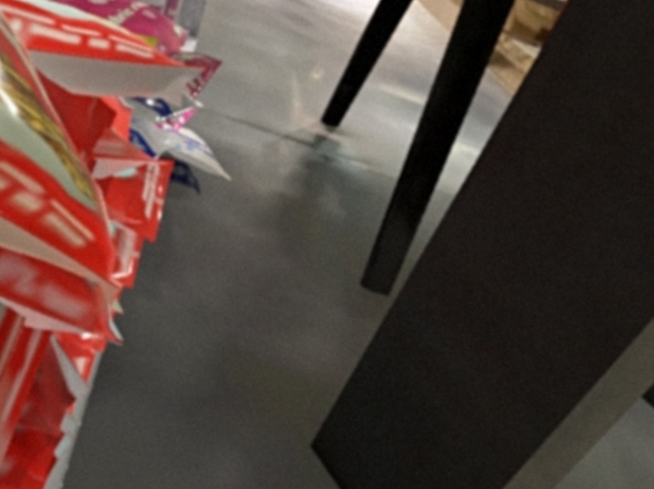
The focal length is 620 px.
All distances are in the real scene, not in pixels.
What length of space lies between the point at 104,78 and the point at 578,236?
292 mm

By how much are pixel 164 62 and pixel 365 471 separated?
41.6cm

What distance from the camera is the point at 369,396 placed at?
521 mm

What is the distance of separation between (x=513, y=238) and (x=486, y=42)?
470 millimetres

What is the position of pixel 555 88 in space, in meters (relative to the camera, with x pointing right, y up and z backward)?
(0.135, 0.094, -0.391)

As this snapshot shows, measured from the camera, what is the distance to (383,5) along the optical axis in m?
1.141

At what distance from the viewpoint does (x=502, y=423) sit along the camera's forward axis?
1.428 feet

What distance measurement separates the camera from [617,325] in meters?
0.378

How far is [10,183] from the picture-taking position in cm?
13.5

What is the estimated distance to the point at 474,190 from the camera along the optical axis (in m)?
0.436

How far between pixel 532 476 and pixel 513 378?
0.093 meters

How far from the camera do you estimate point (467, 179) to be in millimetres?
439

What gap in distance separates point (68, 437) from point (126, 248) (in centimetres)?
9.5

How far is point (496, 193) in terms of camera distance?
1.392 ft

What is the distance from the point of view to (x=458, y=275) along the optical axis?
1.477 ft

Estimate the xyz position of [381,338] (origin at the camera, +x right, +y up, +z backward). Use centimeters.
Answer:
(4.1, -7.5, -50.7)

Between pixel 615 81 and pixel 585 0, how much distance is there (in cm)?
5.1

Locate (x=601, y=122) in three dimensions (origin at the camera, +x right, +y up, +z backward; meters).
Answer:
(0.153, 0.070, -0.374)
